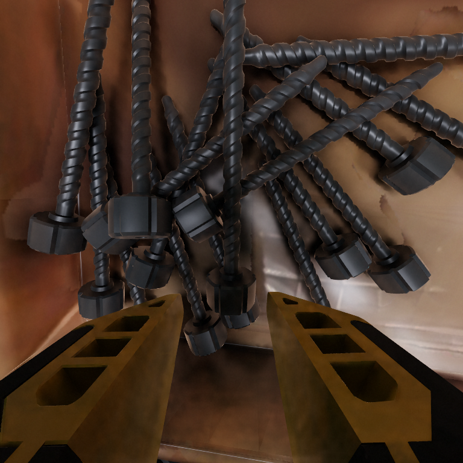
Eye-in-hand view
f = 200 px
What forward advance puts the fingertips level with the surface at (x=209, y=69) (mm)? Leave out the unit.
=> 64
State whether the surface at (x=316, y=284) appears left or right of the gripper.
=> right
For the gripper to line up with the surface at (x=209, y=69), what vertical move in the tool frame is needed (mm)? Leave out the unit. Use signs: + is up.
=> 102
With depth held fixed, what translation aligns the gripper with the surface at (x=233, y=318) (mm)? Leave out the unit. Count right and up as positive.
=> (5, -23)
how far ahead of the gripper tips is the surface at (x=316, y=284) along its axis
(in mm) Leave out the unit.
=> 22
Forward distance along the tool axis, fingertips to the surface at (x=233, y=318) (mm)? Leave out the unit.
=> 10
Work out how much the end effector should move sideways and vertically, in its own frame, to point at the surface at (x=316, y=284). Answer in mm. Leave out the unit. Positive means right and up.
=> (55, -10)
